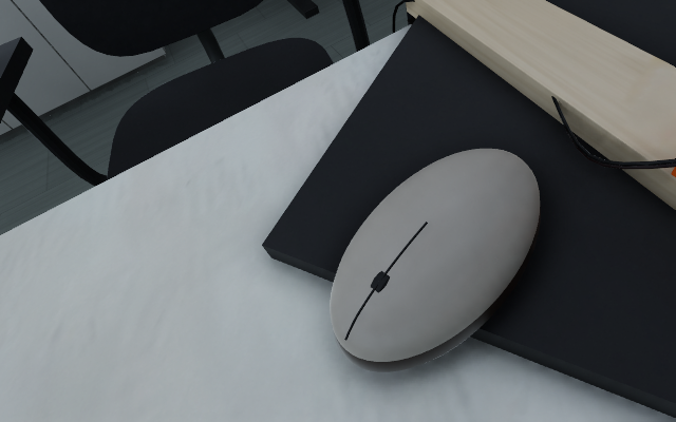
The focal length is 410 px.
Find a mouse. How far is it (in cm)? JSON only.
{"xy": [456, 240], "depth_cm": 14.9}
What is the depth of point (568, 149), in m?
0.20
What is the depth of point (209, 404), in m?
0.18
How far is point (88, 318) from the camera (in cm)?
22.7
